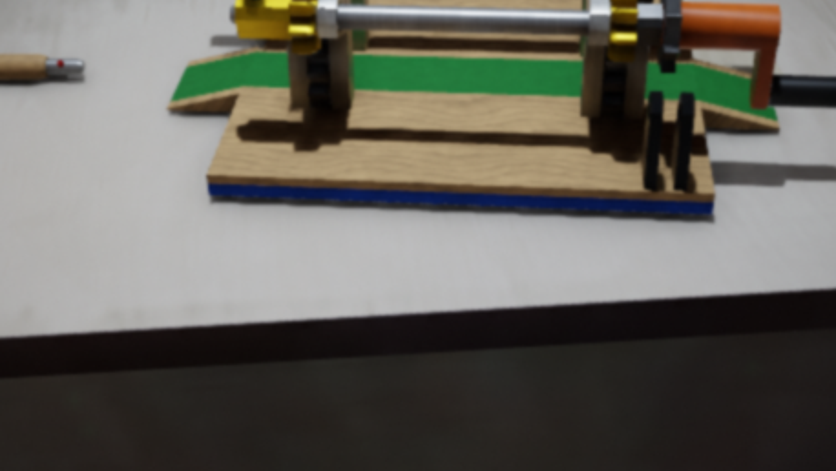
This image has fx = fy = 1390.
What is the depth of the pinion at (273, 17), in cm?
55.6
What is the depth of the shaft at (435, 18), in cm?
54.6
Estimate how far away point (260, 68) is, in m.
0.632
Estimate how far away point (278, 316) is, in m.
0.498
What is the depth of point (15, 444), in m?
0.524
